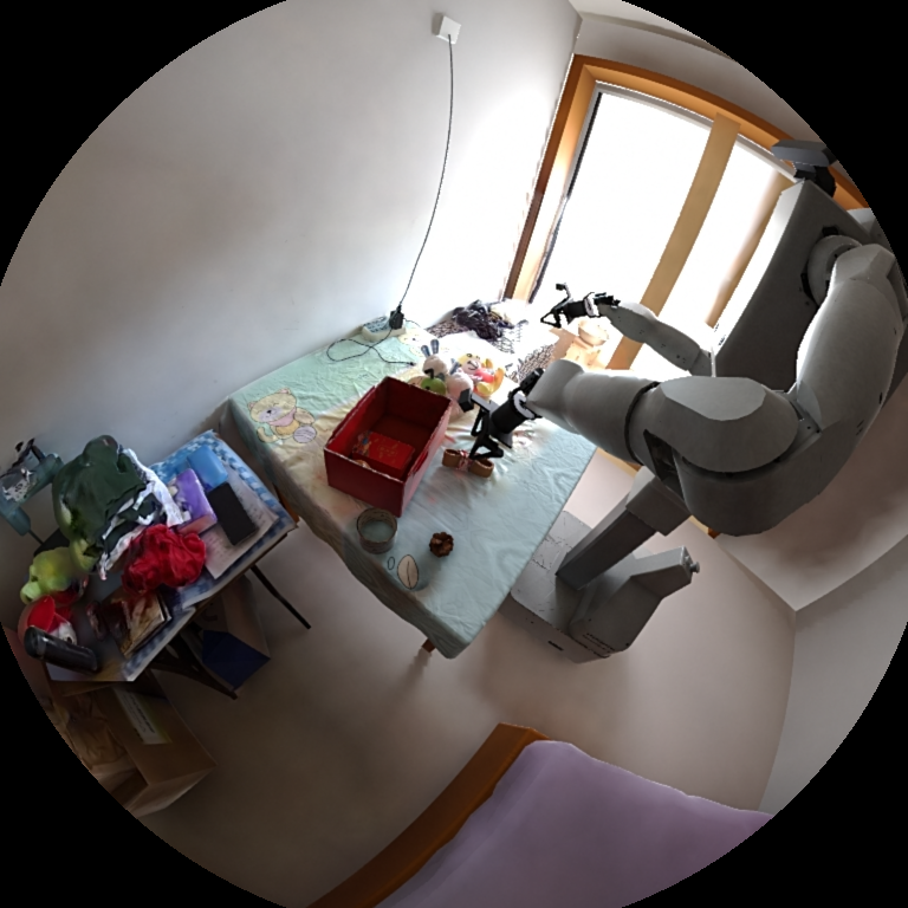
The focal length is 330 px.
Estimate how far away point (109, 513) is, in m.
0.380
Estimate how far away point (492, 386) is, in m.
0.974
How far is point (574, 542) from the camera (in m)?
1.308
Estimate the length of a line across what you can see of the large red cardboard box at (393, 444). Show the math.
True size ≈ 20.9 cm
Endpoints: (344, 417), (428, 463)
Size in pixels = sqrt((428 - 344)^2 + (463 - 417)^2) = 96 px
